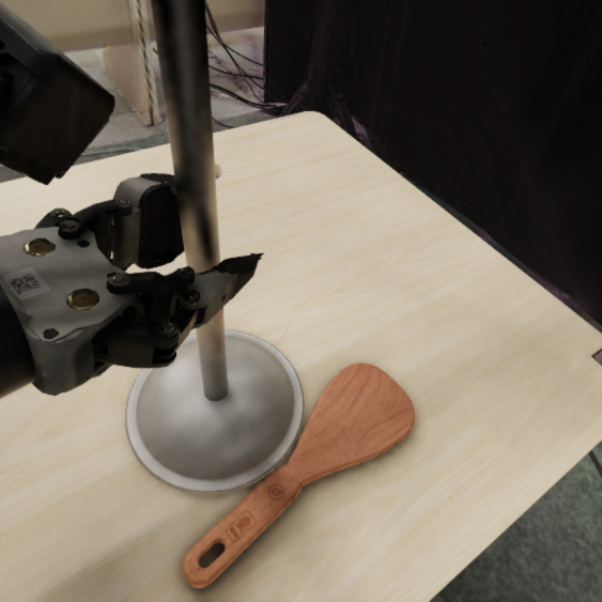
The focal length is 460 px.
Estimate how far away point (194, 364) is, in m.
0.40
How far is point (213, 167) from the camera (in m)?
0.23
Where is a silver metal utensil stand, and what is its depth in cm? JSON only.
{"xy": [213, 449], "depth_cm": 35.7}
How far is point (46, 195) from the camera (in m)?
0.57
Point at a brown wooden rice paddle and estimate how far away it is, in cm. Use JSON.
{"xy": [370, 417], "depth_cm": 39.4}
